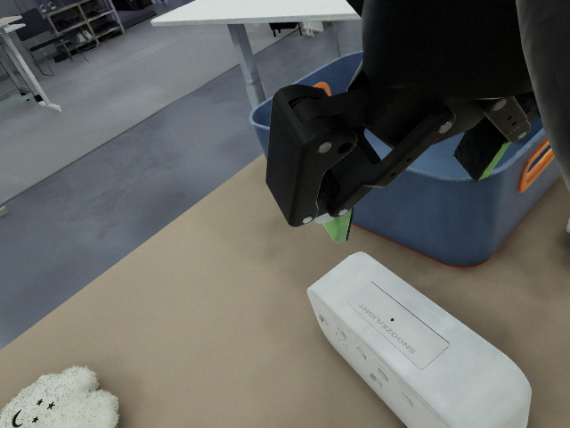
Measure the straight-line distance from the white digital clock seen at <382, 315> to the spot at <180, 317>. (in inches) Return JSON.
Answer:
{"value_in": 8.1}
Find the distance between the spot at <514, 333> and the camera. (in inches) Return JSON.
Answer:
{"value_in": 11.4}
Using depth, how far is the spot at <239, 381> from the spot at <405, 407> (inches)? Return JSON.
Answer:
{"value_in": 5.1}
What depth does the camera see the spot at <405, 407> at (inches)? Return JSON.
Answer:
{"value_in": 9.3}
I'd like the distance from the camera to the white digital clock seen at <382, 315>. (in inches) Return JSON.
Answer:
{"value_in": 9.6}
